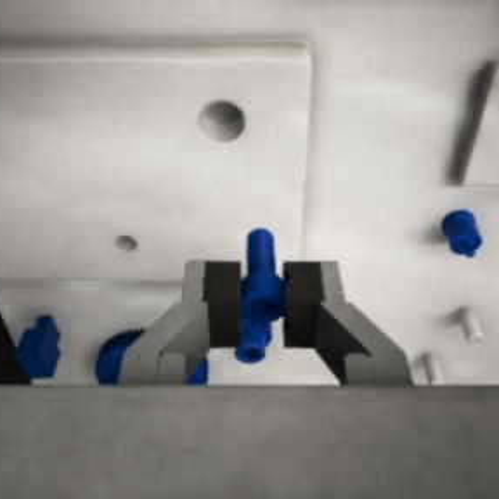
### Not the length, the width: how wide is the blue rectangular block at (38,343)?
0.8 inches.

### What is the length of the blue rectangular block at (38,343) at its widest or tallest, whichever is longer?
1.2 inches.

### which one is more distant the blue rectangular block at (38,343) or the small blue bolt
The blue rectangular block.

